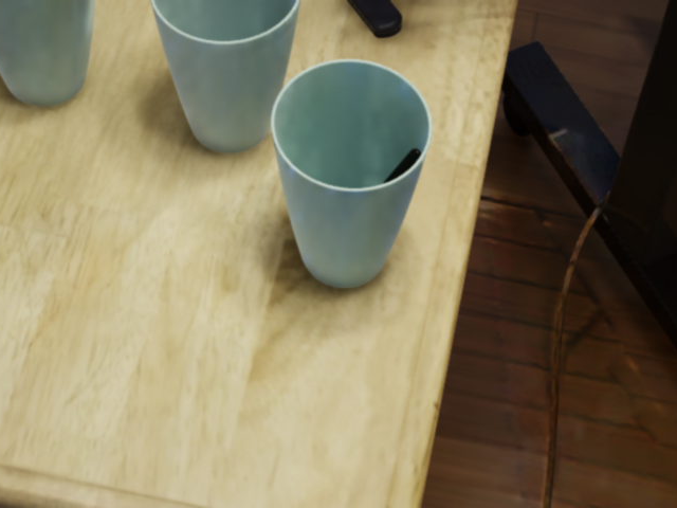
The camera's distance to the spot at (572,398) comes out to 1.95 m.
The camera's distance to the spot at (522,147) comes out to 2.15 m.
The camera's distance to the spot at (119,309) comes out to 0.95 m.
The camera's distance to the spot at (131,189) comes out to 1.00 m.
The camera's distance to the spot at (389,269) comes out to 0.98 m.
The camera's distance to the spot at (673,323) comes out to 1.88 m.
